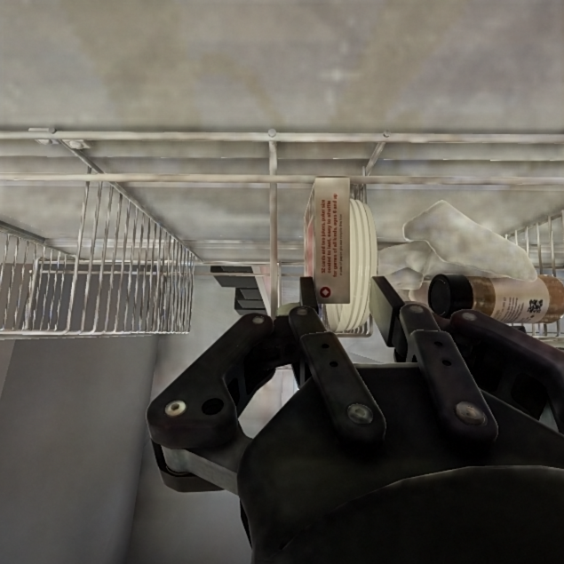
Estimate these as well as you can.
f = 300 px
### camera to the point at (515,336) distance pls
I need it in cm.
10.4 cm

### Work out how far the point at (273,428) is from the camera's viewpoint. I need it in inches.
3.0 in

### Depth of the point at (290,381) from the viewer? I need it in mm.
1611 mm

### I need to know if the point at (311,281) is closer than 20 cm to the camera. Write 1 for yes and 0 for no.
1

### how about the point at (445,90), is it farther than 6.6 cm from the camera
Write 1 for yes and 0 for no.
1

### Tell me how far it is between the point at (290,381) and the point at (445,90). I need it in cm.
160.0 cm

